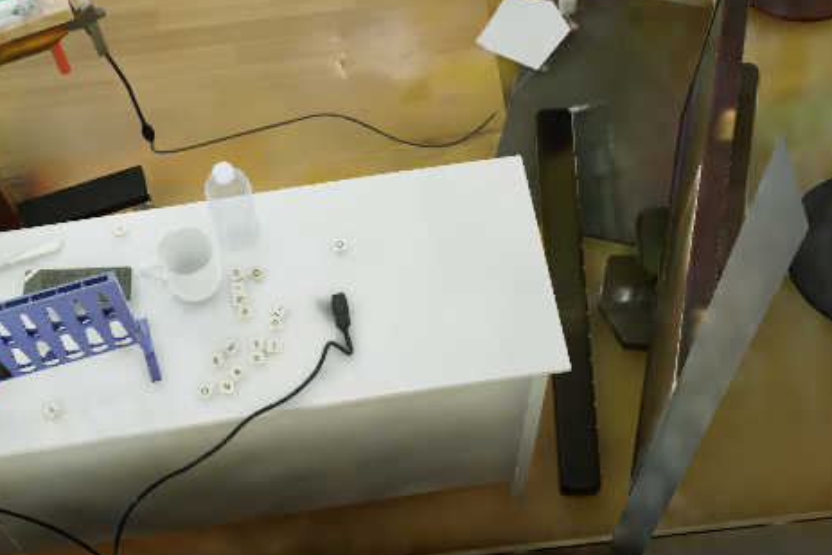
breadth of the white mug - 0.11 meters
camera range to the blue gameboard at pixel (53, 340) - 1.86 meters
